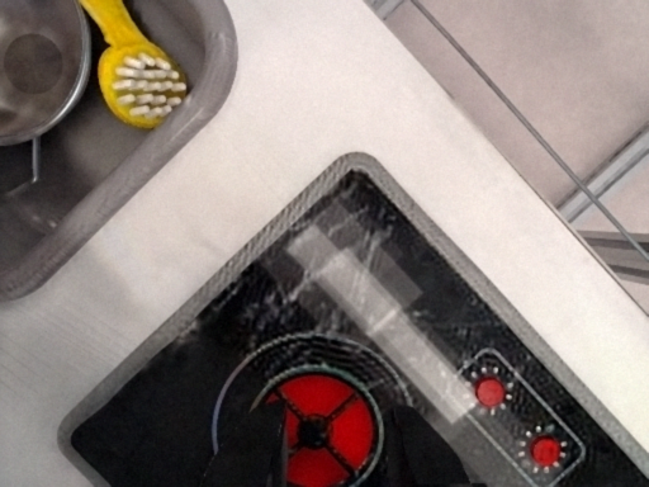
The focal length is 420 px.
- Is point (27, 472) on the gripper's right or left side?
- left
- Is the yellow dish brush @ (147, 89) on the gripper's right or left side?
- left
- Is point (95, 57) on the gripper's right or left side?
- left
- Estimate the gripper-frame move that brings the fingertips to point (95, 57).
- 5.2 inches to the left / 6.5 inches up / 4.0 inches forward
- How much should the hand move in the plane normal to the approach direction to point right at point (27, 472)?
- 5.5 inches to the left / 1.6 inches down
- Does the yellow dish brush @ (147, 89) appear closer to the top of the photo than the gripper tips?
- yes
